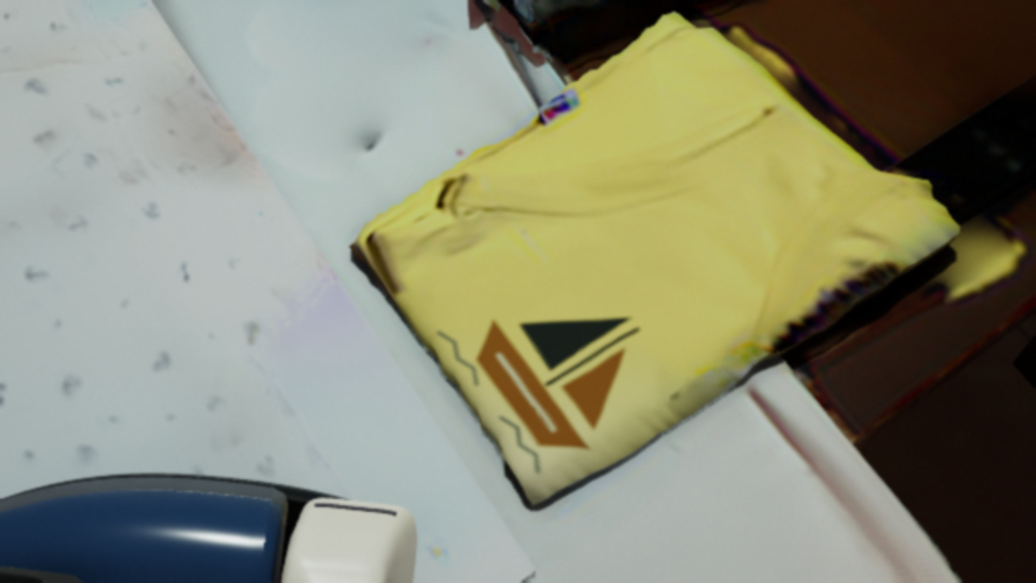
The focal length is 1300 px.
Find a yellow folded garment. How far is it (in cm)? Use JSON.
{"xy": [573, 289], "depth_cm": 56.3}
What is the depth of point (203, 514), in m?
0.428
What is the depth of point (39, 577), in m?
0.394
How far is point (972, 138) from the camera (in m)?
0.597
